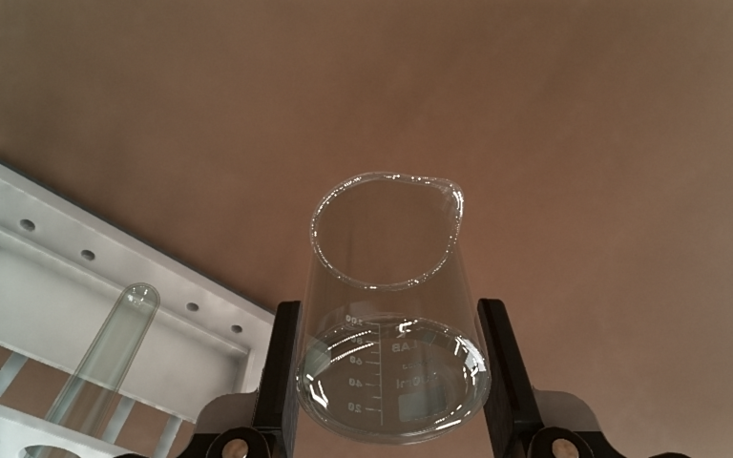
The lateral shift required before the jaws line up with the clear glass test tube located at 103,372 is 11cm to the left.
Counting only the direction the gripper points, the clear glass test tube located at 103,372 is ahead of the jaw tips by 2cm.
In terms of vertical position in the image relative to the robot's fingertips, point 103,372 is further down.
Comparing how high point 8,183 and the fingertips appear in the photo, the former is higher.
